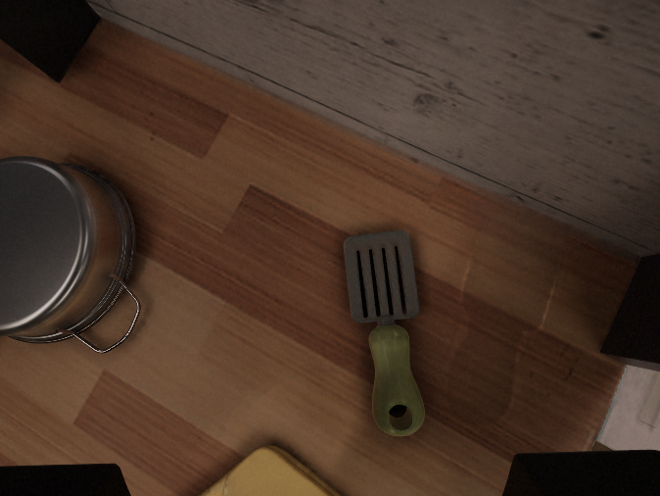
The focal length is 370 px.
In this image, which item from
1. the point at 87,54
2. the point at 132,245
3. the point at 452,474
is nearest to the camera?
the point at 452,474

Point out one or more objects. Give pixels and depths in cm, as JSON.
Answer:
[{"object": "silver metal pot", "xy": [37, 222], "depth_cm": 17.3}]

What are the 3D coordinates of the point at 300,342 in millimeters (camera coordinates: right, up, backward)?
(-15, -47, -184)

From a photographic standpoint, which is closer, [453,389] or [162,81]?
[453,389]

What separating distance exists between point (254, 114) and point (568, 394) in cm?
21.0

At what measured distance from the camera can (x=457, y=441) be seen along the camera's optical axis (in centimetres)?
17.1

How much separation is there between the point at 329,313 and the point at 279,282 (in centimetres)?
3.0

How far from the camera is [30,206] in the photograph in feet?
0.57

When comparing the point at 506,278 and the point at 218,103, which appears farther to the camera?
the point at 218,103

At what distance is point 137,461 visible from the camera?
0.18 meters

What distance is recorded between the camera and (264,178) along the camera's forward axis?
0.652 ft

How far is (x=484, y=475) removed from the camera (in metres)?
0.17

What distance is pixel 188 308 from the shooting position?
0.626 ft

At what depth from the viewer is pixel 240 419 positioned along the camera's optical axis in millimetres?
180

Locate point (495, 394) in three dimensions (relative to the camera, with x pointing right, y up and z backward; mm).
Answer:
(77, -68, -173)

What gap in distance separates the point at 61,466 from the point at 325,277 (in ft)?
0.48

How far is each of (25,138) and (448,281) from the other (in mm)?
250

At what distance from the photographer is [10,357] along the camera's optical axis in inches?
7.63
